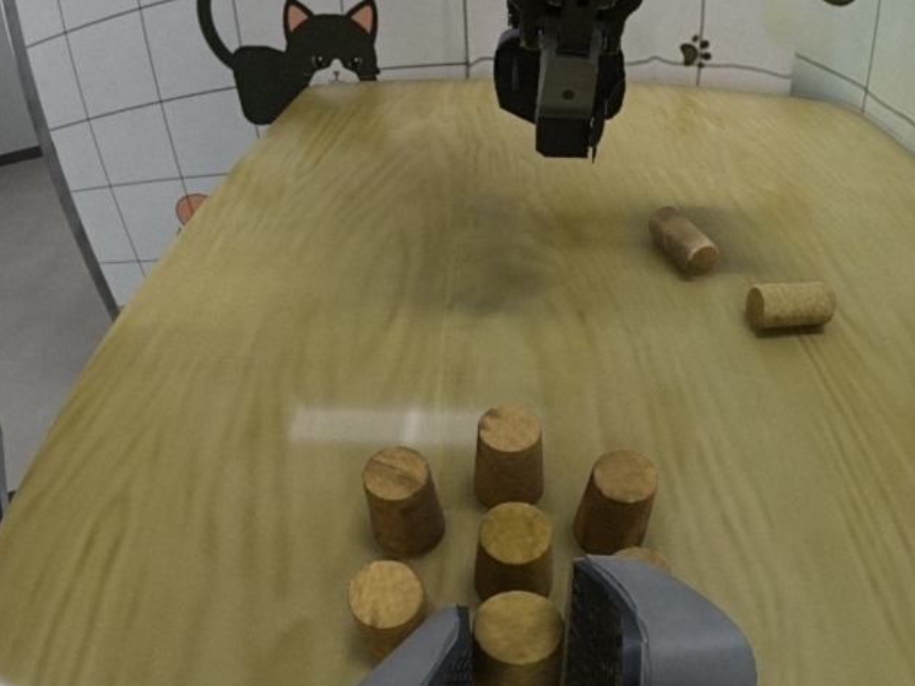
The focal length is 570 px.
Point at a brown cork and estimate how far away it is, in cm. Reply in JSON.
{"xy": [404, 484], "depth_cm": 14.0}
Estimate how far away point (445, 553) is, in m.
0.16
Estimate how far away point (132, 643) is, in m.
0.12
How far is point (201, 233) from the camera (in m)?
0.30
